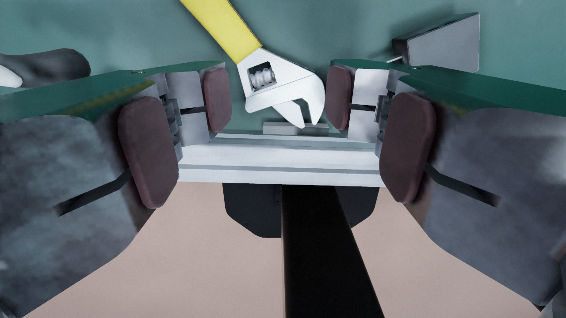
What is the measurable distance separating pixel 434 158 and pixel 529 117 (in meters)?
0.018

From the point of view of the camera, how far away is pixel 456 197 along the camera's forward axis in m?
0.052

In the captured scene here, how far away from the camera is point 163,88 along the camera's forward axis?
88 millimetres

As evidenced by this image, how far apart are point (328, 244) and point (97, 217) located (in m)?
0.432

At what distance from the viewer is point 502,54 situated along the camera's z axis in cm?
15.8

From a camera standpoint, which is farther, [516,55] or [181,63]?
[516,55]

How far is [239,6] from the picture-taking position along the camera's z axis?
143 millimetres

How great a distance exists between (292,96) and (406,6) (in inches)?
3.43

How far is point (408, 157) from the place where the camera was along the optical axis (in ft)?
0.205

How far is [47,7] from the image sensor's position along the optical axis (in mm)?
141

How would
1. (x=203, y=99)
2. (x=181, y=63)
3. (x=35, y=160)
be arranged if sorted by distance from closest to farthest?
(x=35, y=160)
(x=203, y=99)
(x=181, y=63)

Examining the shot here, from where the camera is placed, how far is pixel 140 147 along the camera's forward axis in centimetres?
5.8

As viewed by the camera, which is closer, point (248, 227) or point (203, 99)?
point (203, 99)

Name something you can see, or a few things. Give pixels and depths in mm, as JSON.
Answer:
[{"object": "yellow adjustable wrench", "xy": [277, 96], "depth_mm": 156}]

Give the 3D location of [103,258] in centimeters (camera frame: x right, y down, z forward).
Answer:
(-4.2, 2.3, 5.5)

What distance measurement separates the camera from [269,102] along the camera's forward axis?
0.158 metres

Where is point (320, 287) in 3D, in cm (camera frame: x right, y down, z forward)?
(5.7, 19.8, 36.3)

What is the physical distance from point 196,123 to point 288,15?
0.091 m
